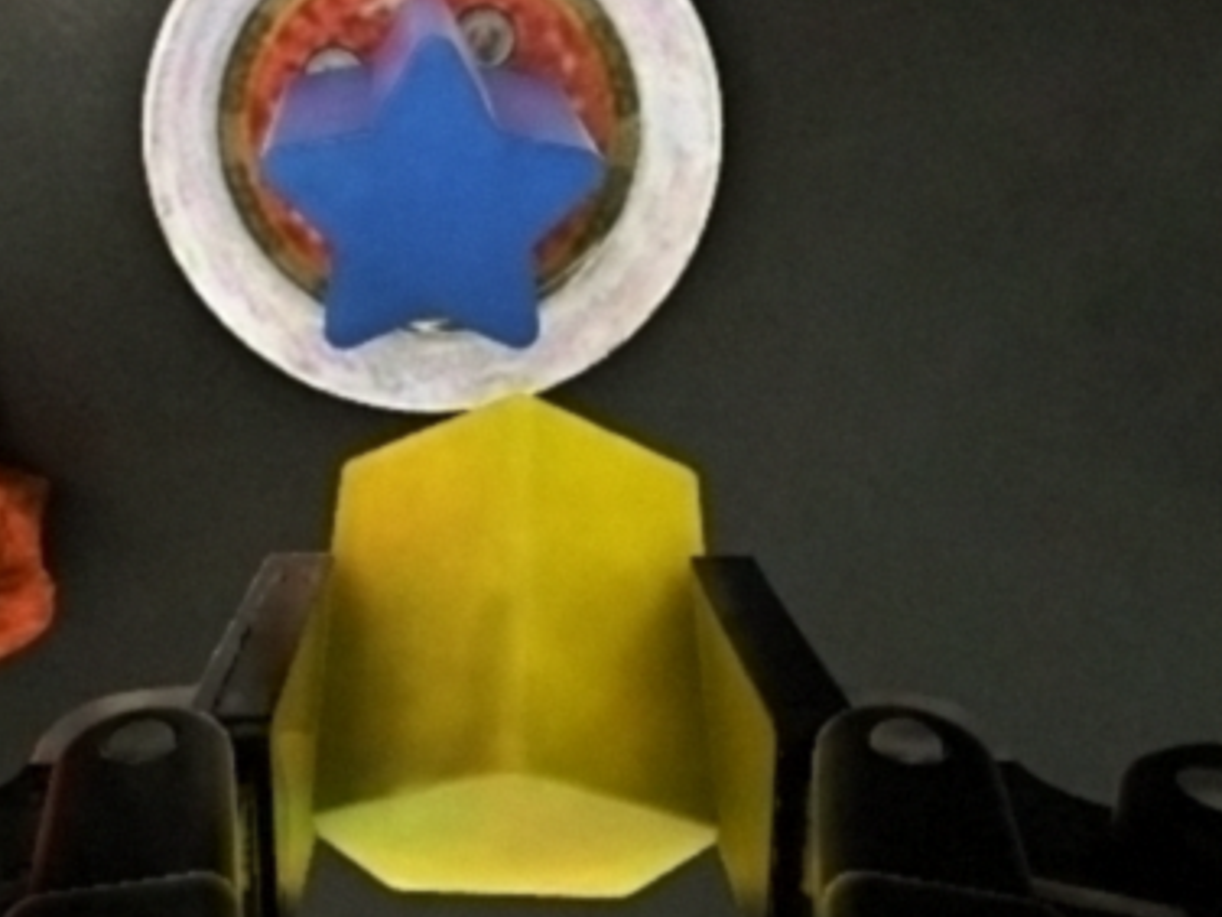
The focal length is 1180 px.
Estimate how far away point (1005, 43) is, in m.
0.19
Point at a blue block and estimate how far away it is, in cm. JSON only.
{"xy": [424, 164], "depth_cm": 14.6}
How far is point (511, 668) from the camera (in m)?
0.10
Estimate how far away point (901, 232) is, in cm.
20.4
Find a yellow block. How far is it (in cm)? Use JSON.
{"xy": [472, 596], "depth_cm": 11.0}
